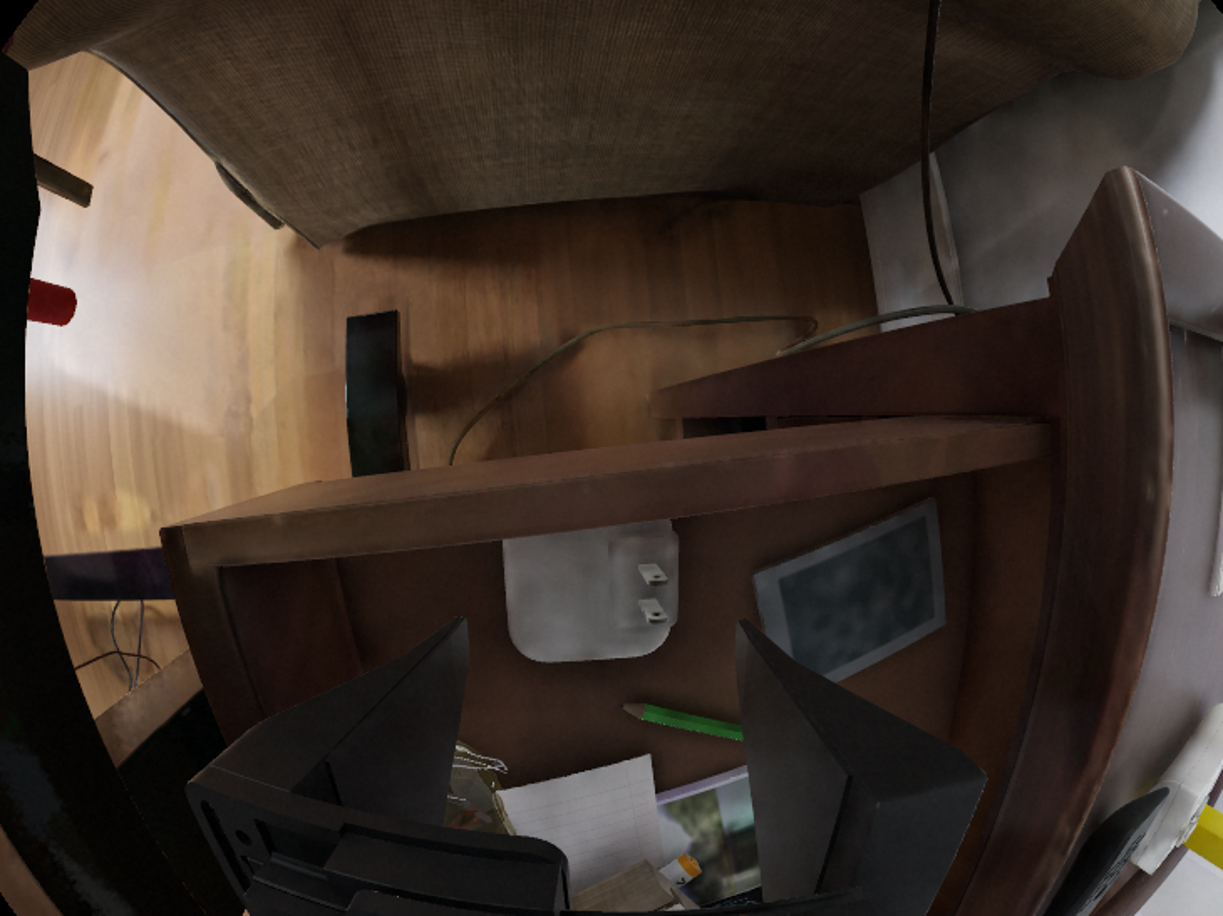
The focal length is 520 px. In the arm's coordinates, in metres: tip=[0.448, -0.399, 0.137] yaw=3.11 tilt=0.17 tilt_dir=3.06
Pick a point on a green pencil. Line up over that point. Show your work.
Green pencil: at (719, 730)
Where the gripper would land: (586, 593)
Gap right in the image: about 0.058 m
Gap up in the image: about -0.076 m
Image right, in the arm's axes = (cos(yaw), sin(yaw)) = (cos(3.11), sin(3.11)) = (-1.000, 0.032)
Image up, in the arm's axes = (-sin(yaw), cos(yaw)) = (-0.032, -1.000)
Move = gap right * image right + gap up * image up = 0.058 * (-1.000, 0.032) + (-0.076) * (-0.032, -1.000) = (-0.056, 0.078) m
Goal = tip + move = (0.448, -0.399) + (-0.056, 0.078) = (0.392, -0.321) m
Distance to move = sqrt((-0.056)^2 + 0.078^2) = 0.096 m
Lined up to begin with (within 0.02 m)? 0.096 >= 0.02, so no
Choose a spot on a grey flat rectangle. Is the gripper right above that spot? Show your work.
Grey flat rectangle: at (820, 615)
Where the gripper would land: (586, 593)
Gap right in the image: about 0.104 m
Gap up in the image: about -0.026 m
Image right, in the arm's axes = (cos(yaw), sin(yaw)) = (cos(3.11), sin(3.11)) = (-1.000, 0.032)
Image up, in the arm's axes = (-sin(yaw), cos(yaw)) = (-0.032, -1.000)
Move = gap right * image right + gap up * image up = 0.104 * (-1.000, 0.032) + (-0.026) * (-0.032, -1.000) = (-0.103, 0.029) m
Goal = tip + move = (0.448, -0.399) + (-0.103, 0.029) = (0.345, -0.370) m
Distance to move = sqrt((-0.103)^2 + 0.029^2) = 0.107 m
Lined up (within 0.02 m)? 0.107 >= 0.02, so no
